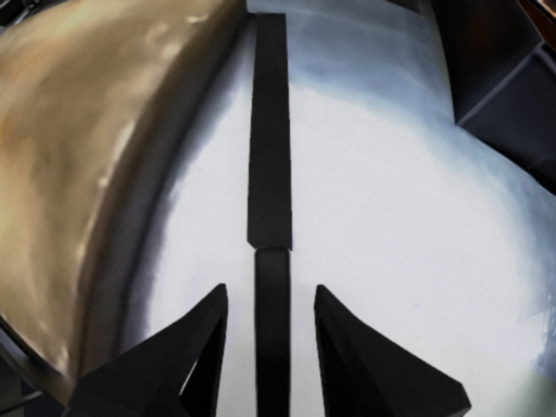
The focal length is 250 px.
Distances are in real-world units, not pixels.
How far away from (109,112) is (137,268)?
87mm

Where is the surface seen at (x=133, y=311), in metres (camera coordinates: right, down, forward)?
(-0.083, 0.059, 0.121)

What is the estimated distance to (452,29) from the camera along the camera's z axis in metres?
0.161

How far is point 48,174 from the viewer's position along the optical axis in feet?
0.330

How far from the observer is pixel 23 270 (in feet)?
0.286

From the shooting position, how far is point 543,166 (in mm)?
140

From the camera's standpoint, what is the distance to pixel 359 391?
0.159 feet

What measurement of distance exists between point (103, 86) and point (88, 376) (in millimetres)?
148

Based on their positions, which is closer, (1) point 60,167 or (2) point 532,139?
(1) point 60,167

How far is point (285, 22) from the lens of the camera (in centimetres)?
17.4

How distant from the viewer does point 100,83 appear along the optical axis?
0.376ft

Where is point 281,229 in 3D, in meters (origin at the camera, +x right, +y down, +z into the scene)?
(0.002, 0.011, 0.134)

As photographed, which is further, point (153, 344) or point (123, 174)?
point (123, 174)

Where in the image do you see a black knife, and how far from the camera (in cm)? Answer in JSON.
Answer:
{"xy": [276, 201], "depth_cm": 13.7}

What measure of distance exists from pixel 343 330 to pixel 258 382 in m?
0.073

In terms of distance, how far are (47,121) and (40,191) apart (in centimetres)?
5.1

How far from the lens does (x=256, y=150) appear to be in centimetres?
14.4

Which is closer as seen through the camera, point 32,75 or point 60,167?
point 60,167
